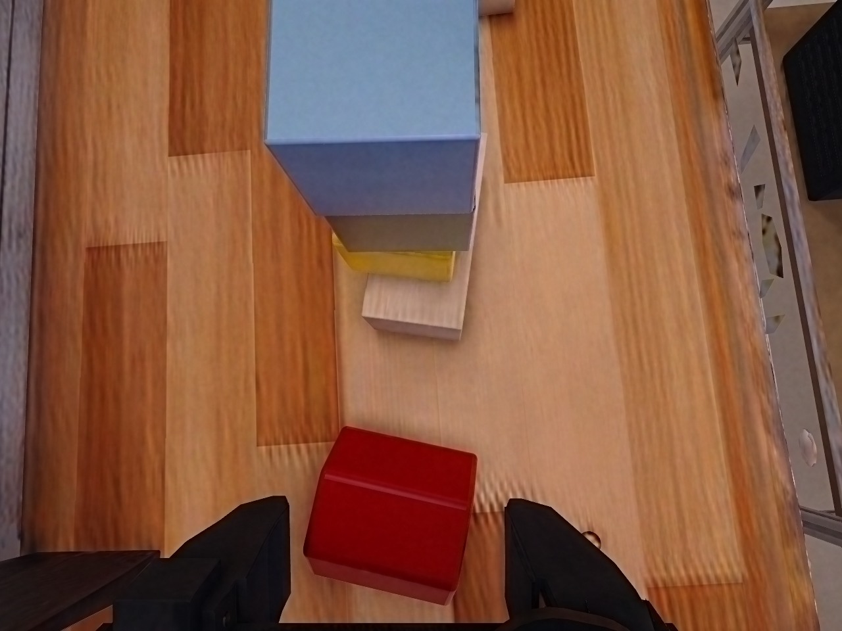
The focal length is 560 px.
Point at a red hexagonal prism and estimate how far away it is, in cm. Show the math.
Position in the image: (359, 537)
Endpoints: (314, 497), (468, 531)
Span in the image = √((468 − 314)² + (531 − 497)²) = 158 px
Real span ≈ 4.0 cm
Depth = focal length × real span ÷ span in the image = 560 × 4.0 ÷ 158 = 14.2 cm
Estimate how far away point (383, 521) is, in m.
0.142
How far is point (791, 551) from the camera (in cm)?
17.2
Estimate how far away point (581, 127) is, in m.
0.197
